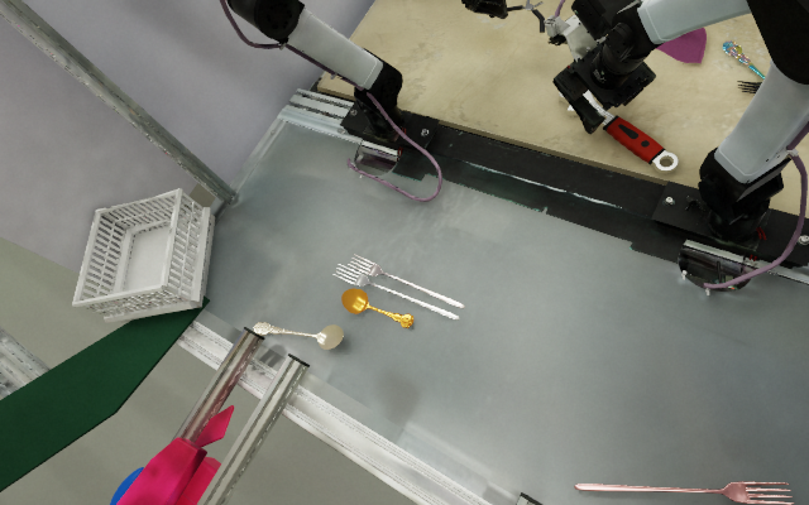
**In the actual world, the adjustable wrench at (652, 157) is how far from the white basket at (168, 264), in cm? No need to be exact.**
A string stretched from the adjustable wrench at (652, 157) to the white basket at (168, 264) would measure 84 cm.

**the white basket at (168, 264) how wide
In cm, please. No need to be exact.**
The estimated width of the white basket at (168, 264) is 23 cm.

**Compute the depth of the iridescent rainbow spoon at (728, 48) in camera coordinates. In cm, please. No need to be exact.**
From where the picture was taken, the iridescent rainbow spoon at (728, 48) is about 91 cm away.

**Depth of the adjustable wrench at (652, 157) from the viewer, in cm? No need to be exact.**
The distance between the lens and the adjustable wrench at (652, 157) is 85 cm.

